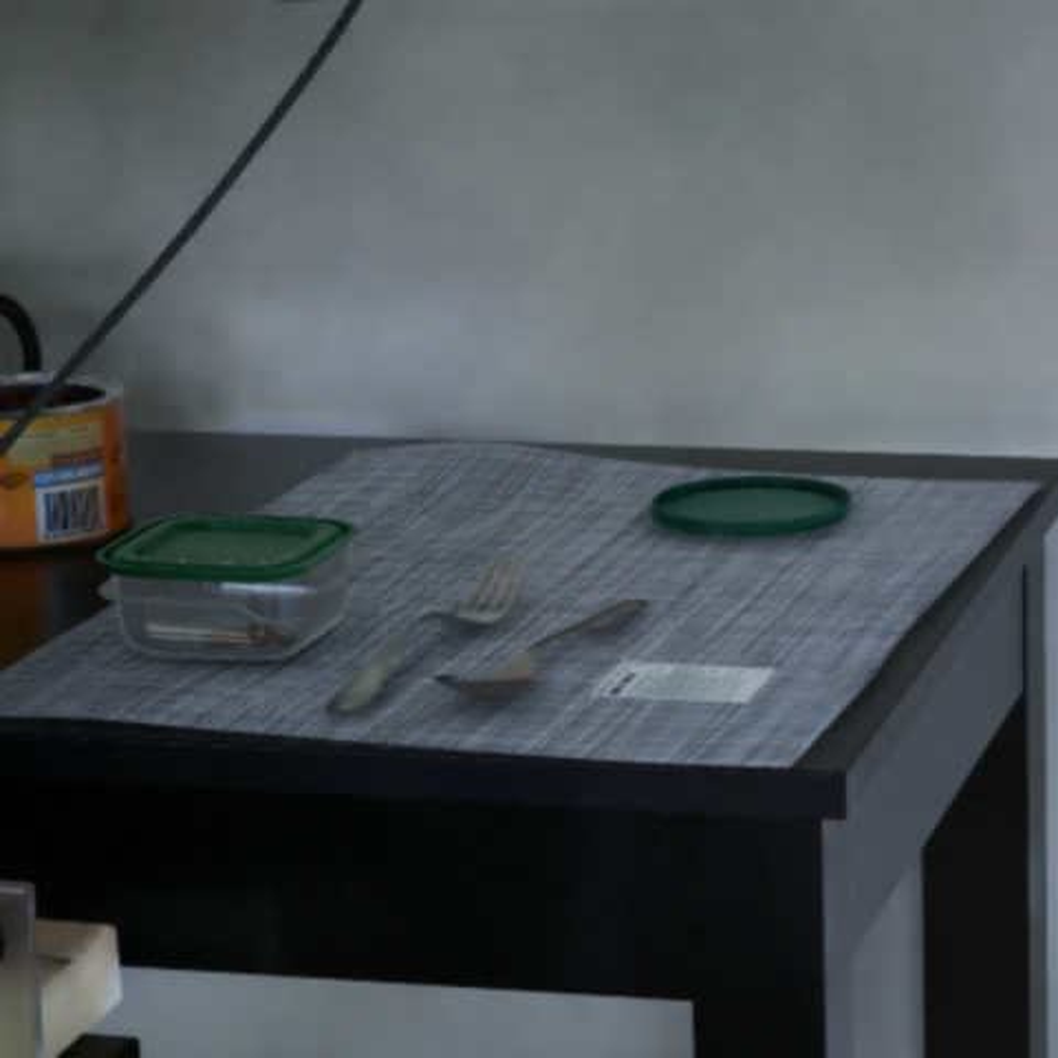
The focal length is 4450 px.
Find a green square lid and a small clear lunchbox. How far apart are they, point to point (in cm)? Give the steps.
Green square lid: at (281, 549), depth ≈ 174.9 cm
Small clear lunchbox: at (311, 596), depth ≈ 172.6 cm
Offset across the image ≈ 2.3 cm
Depth offset = 174.9 - 172.6 = 2.3 cm
Distance = √(offset across the image² + depth offset²) = √(2.3² + 2.3²) = 3.3 cm
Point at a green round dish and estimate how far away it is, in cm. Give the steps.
Location: (717, 497)
Edge pixels: (650, 506), (850, 506)
Span in pixels = 850 - 650 = 200 px
Real span ≈ 8.7 cm
Depth = focal length · real span / span in pixels = 4450 · 8.7 / 200 = 193.6 cm
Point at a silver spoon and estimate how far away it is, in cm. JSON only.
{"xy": [516, 675], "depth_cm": 168.6}
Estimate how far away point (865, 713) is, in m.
1.647
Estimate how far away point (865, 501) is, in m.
1.967
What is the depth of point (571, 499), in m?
1.983
